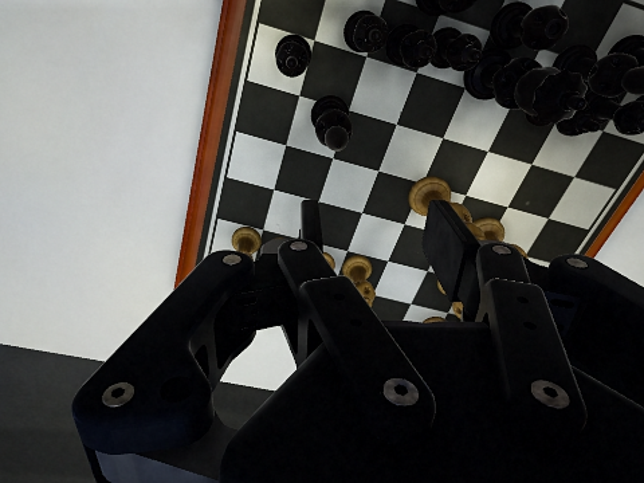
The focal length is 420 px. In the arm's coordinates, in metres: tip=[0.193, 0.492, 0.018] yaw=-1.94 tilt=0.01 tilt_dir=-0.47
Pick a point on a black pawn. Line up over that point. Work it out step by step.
Black pawn: at (458, 50)
Going straight down, the gripper lands at: (343, 147)
Error right in the image: about 0.070 m
Error up in the image: about 0.053 m
Image right, in the arm's axes = (cos(yaw), sin(yaw)) = (cos(-1.94), sin(-1.94)) = (-0.361, -0.933)
Image up, in the arm's axes = (-sin(yaw), cos(yaw)) = (0.933, -0.361)
Move = error right * image right + error up * image up = 0.070 * (-0.361, -0.933) + 0.053 * (0.933, -0.361) = (0.024, -0.084) m
Goal = tip + move = (0.193, 0.492) + (0.024, -0.084) = (0.217, 0.408) m
Length of the move = sqrt(0.024^2 + (-0.084)^2) = 0.087 m
Lined up before the move (within 0.02 m)? 0.087 >= 0.02, so no
